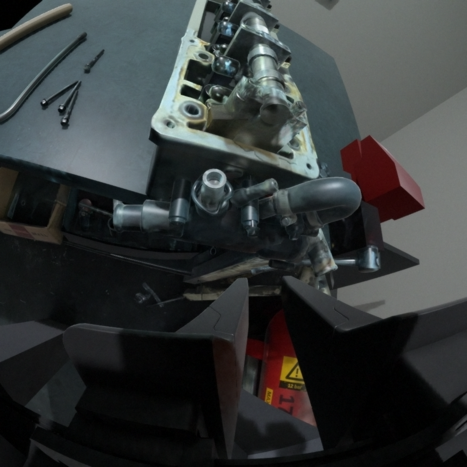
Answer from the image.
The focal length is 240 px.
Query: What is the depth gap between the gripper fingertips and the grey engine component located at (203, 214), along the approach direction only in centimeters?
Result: roughly 8 cm
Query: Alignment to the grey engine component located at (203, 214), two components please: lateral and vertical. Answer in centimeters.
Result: left by 4 cm; up by 2 cm
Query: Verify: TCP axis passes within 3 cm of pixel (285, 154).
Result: no
